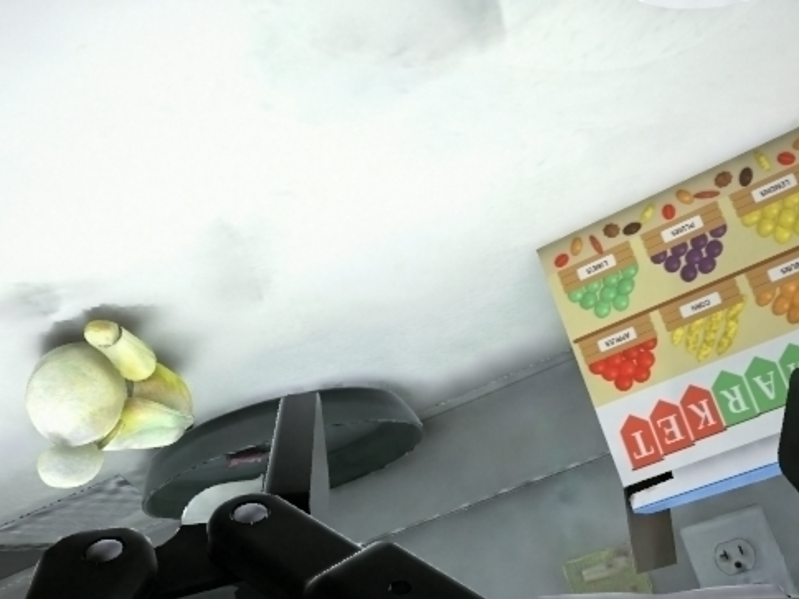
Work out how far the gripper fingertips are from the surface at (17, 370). About 406 mm.
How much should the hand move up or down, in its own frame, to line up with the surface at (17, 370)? Down by 128 mm.
